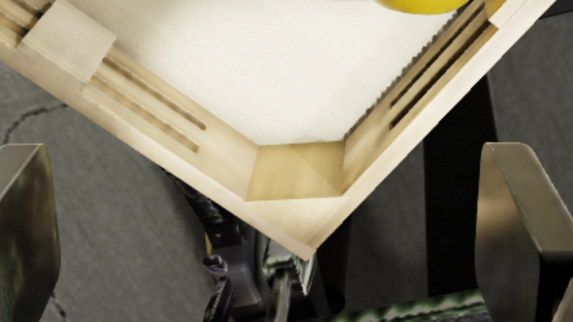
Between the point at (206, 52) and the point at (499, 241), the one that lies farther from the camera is the point at (206, 52).
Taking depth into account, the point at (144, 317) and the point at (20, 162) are 139.8 centimeters apart.
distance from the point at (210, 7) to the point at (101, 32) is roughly 5.0 centimeters
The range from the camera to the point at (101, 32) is 42.6 centimeters.
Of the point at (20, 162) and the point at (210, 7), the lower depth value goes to the point at (20, 162).
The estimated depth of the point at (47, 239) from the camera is 13.8 centimeters.
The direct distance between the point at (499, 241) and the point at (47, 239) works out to 6.4 centimeters.
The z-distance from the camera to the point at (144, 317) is 149.3 centimeters.
